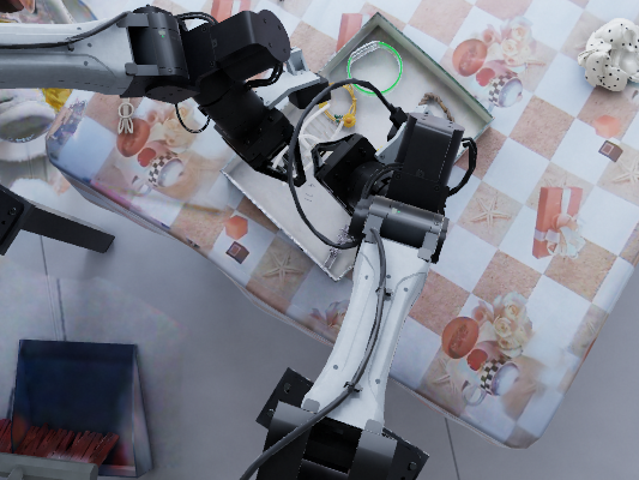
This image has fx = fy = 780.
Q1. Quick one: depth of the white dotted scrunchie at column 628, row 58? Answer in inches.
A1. 39.9

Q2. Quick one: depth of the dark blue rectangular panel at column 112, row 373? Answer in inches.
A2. 62.6

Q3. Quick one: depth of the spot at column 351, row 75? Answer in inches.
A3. 41.3

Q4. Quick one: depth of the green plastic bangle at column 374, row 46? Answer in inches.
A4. 40.6

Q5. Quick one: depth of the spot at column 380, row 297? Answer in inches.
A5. 24.9

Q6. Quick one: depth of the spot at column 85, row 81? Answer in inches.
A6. 29.2

